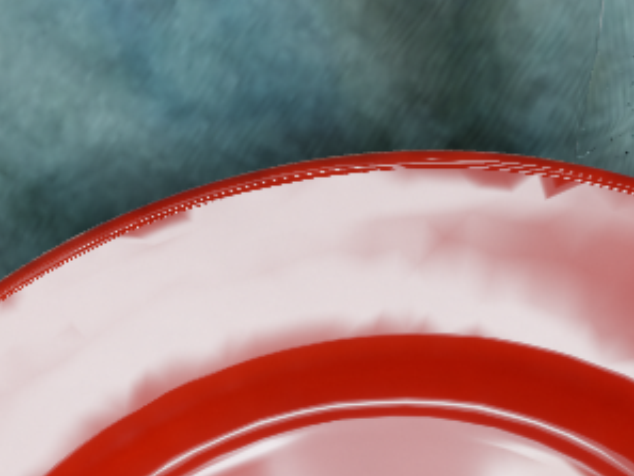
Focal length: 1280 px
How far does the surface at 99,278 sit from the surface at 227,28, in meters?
The actual distance between the surface at 227,28 and the surface at 99,278 is close to 0.051 m.
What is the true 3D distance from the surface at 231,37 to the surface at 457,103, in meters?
The estimated distance from the surface at 457,103 to the surface at 231,37 is 0.043 m.
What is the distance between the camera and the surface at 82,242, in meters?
Seen from the camera, the surface at 82,242 lies at a depth of 0.205 m.
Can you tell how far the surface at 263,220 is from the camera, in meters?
The camera is separated from the surface at 263,220 by 0.211 m.
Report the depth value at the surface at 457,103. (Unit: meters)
The camera sees the surface at 457,103 at a depth of 0.237 m.
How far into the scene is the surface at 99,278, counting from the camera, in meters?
The camera sees the surface at 99,278 at a depth of 0.208 m.
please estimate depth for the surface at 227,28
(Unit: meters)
Measured from the camera, the surface at 227,28 is 0.226 m away.
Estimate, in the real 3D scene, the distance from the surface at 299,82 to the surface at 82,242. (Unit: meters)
The real-world distance between the surface at 299,82 and the surface at 82,242 is approximately 0.052 m.
